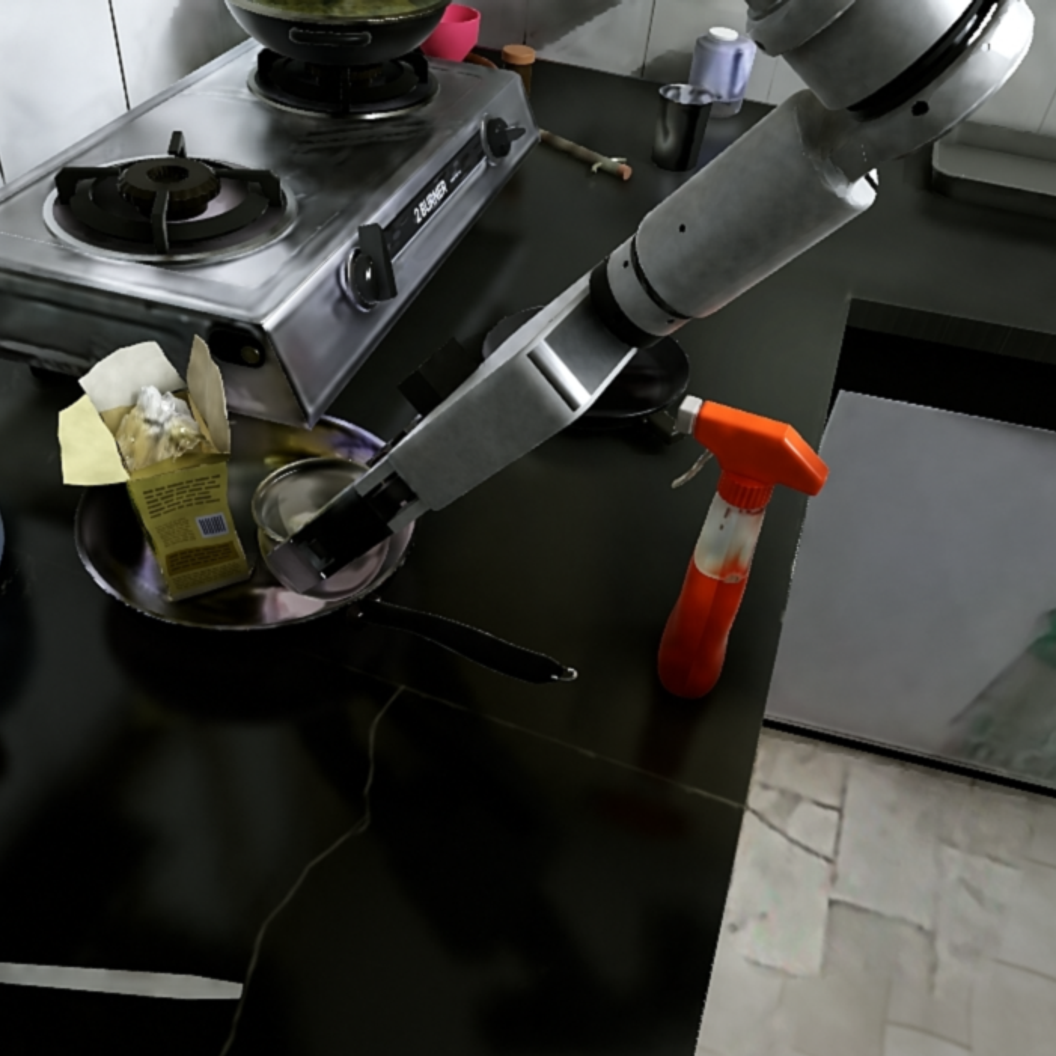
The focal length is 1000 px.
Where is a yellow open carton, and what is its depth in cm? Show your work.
Position in the image: (187, 532)
Edge pixels: (130, 346), (165, 579)
Size in the image = √((165 − 130)² + (579 − 346)²) = 236 px
Physical size ≈ 16.3 cm
Depth = focal length × physical size ÷ size in the image = 1000 × 16.3 ÷ 236 = 69.1 cm
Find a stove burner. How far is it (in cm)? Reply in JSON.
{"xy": [154, 234], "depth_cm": 79.5}
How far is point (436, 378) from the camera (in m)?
0.558
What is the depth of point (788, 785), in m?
1.640
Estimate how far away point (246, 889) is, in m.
0.573
